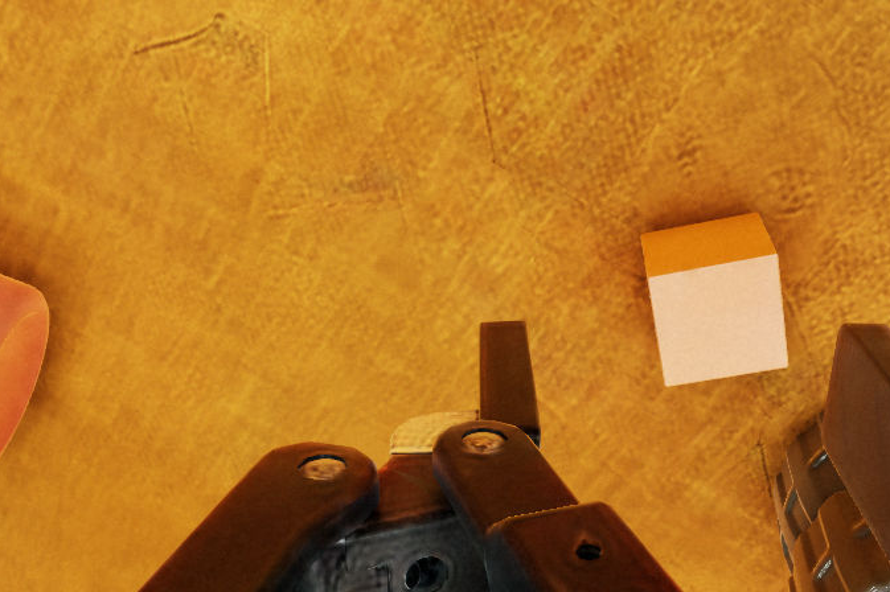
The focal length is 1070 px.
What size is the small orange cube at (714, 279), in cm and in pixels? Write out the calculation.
Physical size ≈ 3.4 cm
Edge pixels: (705, 222), (730, 376)
Size in pixels = √((730 - 705)² + (376 - 222)²) = 156 px
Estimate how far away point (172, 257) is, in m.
0.24
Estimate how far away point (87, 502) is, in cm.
28.4
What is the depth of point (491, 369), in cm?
14.8
